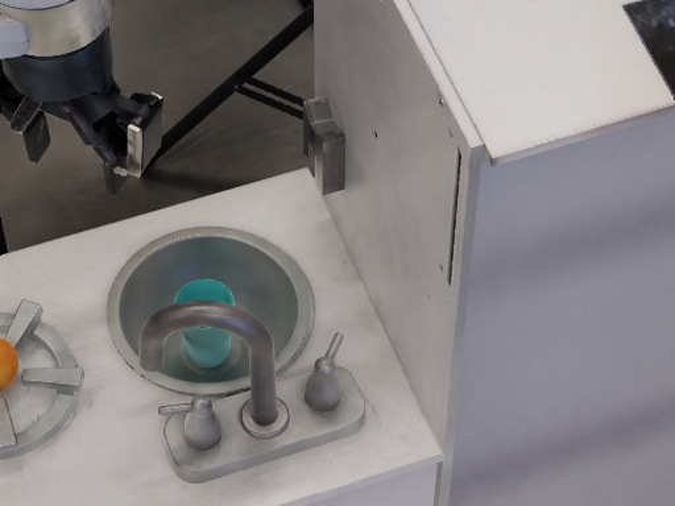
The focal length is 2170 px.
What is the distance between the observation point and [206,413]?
1632mm

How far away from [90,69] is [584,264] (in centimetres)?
38.9

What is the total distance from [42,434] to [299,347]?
8.55 inches

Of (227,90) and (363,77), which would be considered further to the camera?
(227,90)

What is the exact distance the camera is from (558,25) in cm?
143.8

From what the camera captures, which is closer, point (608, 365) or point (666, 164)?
point (666, 164)

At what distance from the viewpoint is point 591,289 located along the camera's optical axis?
1594 mm

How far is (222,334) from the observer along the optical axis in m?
1.760

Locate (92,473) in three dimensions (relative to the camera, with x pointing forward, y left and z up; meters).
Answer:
(1.671, 0.189, -0.170)

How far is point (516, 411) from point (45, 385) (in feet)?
1.212

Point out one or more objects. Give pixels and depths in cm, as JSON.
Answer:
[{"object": "tap spout", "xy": [265, 360], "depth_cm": 160.1}, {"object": "faucet handle", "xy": [201, 414], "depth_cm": 163.1}]

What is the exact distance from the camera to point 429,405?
168.7 centimetres

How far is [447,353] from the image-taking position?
5.198ft

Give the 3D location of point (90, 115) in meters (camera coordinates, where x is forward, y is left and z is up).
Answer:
(1.477, 0.169, 0.094)

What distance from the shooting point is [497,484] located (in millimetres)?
1791

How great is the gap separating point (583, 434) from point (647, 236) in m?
0.266

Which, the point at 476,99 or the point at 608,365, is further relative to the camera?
the point at 608,365

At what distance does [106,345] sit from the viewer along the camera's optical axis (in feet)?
5.708
